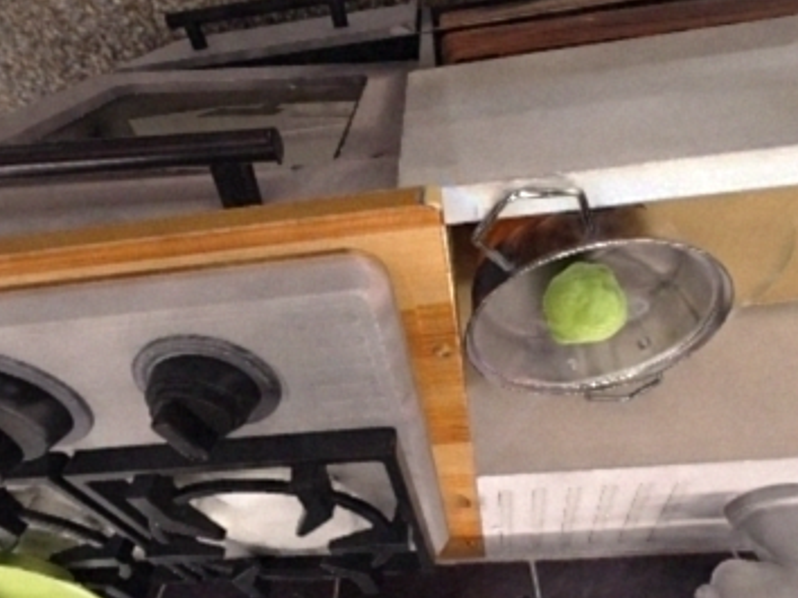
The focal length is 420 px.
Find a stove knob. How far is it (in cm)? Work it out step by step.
Pixel: (183, 396)
Endpoints: (153, 368), (236, 430)
Size in pixels = √((236 - 153)² + (430 - 368)²) = 104 px
True size ≈ 3.2 cm
Distance = focal length × true size / size in pixels = 420 × 3.2 / 104 = 12.9 cm
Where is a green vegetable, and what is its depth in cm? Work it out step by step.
Pixel: (571, 314)
Endpoints: (584, 264), (584, 342)
Size in pixels = 342 - 264 = 78 px
True size ≈ 2.9 cm
Distance = focal length × true size / size in pixels = 420 × 2.9 / 78 = 15.6 cm
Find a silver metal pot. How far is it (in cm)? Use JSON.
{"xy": [512, 341], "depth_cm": 20.4}
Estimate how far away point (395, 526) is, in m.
0.191
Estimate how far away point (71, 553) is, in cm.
20.2
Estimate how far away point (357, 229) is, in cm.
12.0
